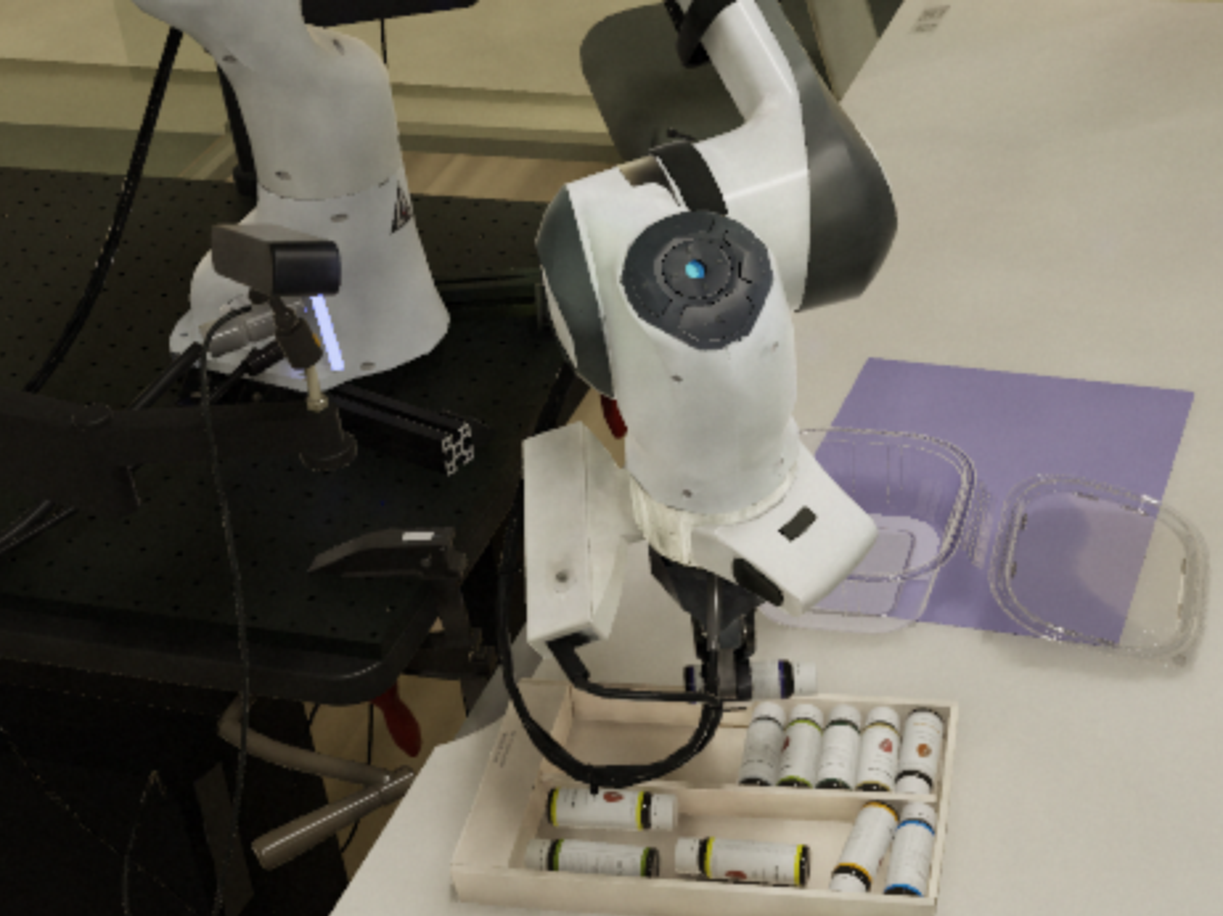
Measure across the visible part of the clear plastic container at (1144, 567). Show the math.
Physical size ≈ 14.4 cm
Edge pixels: (995, 542), (1207, 594)
Size in pixels = sqrt((1207 - 995)^2 + (594 - 542)^2) = 218 px
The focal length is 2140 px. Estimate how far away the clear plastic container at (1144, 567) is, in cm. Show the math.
Distance from the camera = focal length * physical size / size in pixels = 2140 * 14.4 / 218 = 141.4 cm
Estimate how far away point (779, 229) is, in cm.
105.1
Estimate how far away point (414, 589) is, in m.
1.464
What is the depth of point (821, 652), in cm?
142.6
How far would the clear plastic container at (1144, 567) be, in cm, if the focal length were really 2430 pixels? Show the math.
Distance from the camera = focal length * physical size / size in pixels = 2430 * 14.4 / 218 = 160.5 cm
